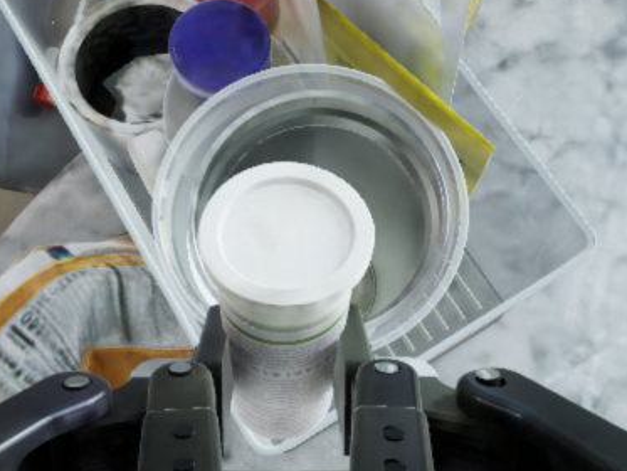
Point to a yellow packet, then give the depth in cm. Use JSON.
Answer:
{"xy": [377, 64], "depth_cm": 27.2}

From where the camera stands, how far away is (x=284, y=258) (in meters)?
0.137

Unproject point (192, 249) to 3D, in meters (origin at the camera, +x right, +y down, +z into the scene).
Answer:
(-0.045, 0.005, 0.270)

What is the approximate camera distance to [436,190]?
0.285 meters

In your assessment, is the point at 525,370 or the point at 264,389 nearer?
the point at 264,389

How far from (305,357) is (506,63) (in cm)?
33.5

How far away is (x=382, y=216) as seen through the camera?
348 millimetres

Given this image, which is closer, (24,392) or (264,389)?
(24,392)

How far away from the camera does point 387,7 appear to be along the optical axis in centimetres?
28.2

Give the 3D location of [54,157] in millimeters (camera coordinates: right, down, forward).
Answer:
(-272, -82, 756)

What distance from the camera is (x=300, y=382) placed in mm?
169

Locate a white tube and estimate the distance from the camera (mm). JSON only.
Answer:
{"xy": [269, 392], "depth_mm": 173}

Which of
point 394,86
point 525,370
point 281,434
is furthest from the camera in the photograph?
point 525,370

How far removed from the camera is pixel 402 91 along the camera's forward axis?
0.273 m

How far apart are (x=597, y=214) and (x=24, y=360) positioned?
1.013 ft

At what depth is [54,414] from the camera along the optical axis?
0.399 feet

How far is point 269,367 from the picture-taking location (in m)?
0.160

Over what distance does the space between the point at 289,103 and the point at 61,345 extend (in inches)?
5.66

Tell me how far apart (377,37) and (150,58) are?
133 millimetres
